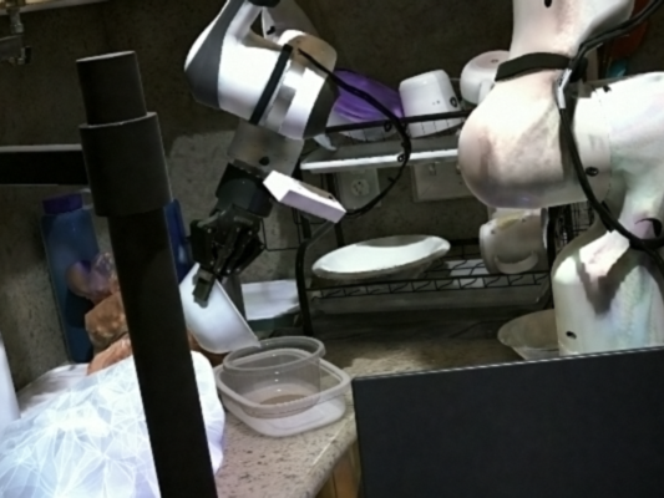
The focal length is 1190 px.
[request] What's the camera depth reading for the point at (183, 23) in meters? Answer in a sentence.
[reply] The camera sees the point at (183, 23) at a depth of 2.2m.
[request] In this picture, how far from the camera is the black dish rack @ (299, 267) in meters? Answer in a sentence.
[reply] The black dish rack @ (299, 267) sits 1.9m from the camera.
[request] I need to know: is the white dish @ (353, 269) over 4m from the camera? Yes or no?
[reply] no
[request] Estimate the real-world distance between the black dish rack @ (299, 267) and the point at (477, 162). [meters] Answer in a sentence.
[reply] distance from the black dish rack @ (299, 267) to the point at (477, 162) is roughly 0.8m
[request] Is the point at (657, 169) or the point at (300, 468) the nearer one? Answer in a sentence.
[reply] Of the two, the point at (657, 169) and the point at (300, 468), the one nearest the camera is the point at (657, 169).
[request] Looking at this photo, is the point at (206, 188) farther from the camera than the point at (218, 234)? Yes or no?
[reply] yes
[request] Please report the distance between the lens and the point at (477, 162). [meters] Answer in a sentence.
[reply] The distance between the lens and the point at (477, 162) is 1.1m.
[request] From this vantage point, how far off is the point at (1, 54) in meters? Answer in a sentence.
[reply] The range from the camera to the point at (1, 54) is 1.2m.
